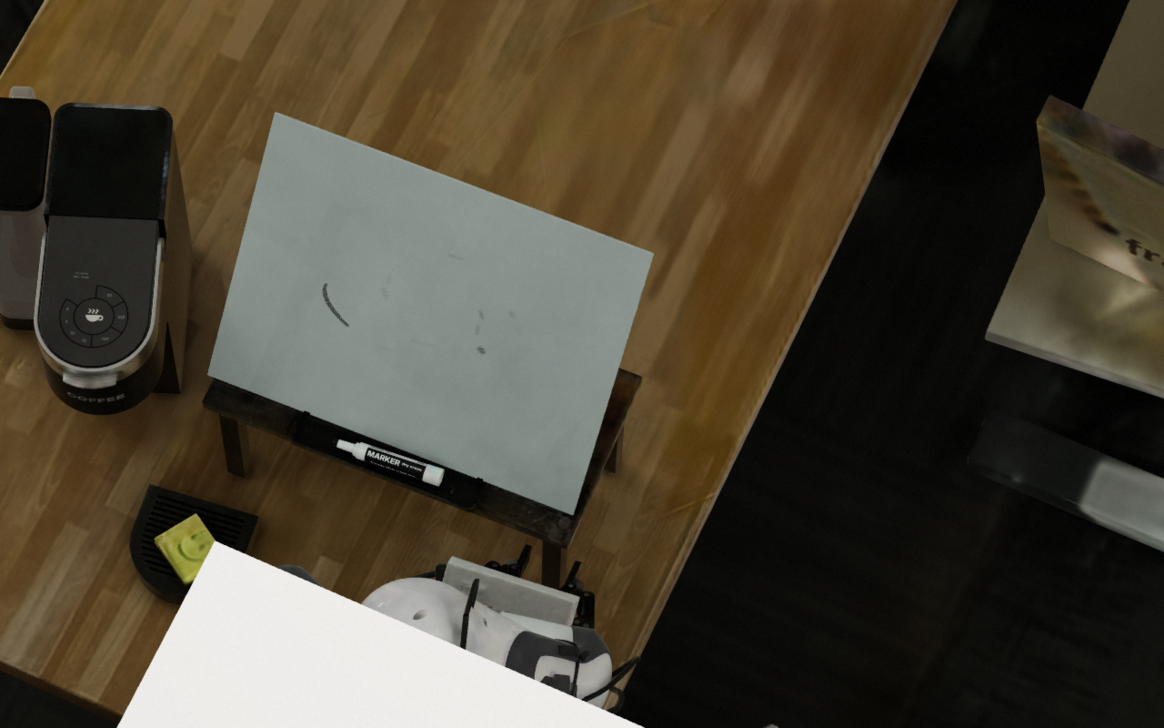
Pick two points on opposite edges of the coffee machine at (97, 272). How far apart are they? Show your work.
Real size: about 31.4 cm
Endpoints: (85, 412), (112, 103)
Size in the image = sqrt((112 - 85)^2 + (412 - 103)^2) = 310 px
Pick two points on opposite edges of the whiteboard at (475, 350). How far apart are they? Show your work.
Real size: about 39.7 cm
Endpoints: (236, 261), (608, 400)
Size in the image = sqrt((608 - 236)^2 + (400 - 261)^2) = 397 px
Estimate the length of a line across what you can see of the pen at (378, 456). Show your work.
Real size: about 9.8 cm
Endpoints: (332, 441), (424, 472)
Size in the image = sqrt((424 - 332)^2 + (472 - 441)^2) = 97 px
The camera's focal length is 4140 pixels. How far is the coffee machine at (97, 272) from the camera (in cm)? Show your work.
Depth = focal length * real size / size in the image = 4140 * 31.4 / 310 = 419.3 cm
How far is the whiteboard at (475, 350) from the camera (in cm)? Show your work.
Depth = focal length * real size / size in the image = 4140 * 39.7 / 397 = 414.0 cm
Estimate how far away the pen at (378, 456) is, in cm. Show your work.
Depth = focal length * real size / size in the image = 4140 * 9.8 / 97 = 418.3 cm
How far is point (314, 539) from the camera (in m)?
4.32
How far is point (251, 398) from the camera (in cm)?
416.6
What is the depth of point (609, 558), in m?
4.31
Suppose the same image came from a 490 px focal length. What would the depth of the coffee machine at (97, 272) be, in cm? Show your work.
Depth = focal length * real size / size in the image = 490 * 31.4 / 310 = 49.6 cm
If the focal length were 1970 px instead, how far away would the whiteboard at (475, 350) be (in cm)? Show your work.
Depth = focal length * real size / size in the image = 1970 * 39.7 / 397 = 197.0 cm
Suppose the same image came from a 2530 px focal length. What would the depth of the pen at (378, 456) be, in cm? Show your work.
Depth = focal length * real size / size in the image = 2530 * 9.8 / 97 = 255.6 cm
